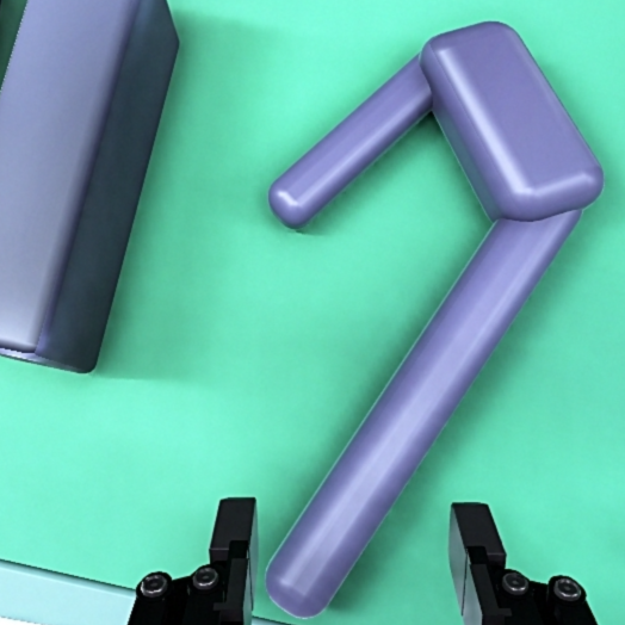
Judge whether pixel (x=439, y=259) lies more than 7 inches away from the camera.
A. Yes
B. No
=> A
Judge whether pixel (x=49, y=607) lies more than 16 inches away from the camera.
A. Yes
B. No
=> B
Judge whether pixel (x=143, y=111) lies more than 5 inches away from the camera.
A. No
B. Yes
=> B
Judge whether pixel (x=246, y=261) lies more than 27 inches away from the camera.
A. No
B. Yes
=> A
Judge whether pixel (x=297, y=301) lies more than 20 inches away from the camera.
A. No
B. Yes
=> A
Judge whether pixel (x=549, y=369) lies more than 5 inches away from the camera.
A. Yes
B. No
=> A
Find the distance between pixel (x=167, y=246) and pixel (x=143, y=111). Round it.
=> 2 inches
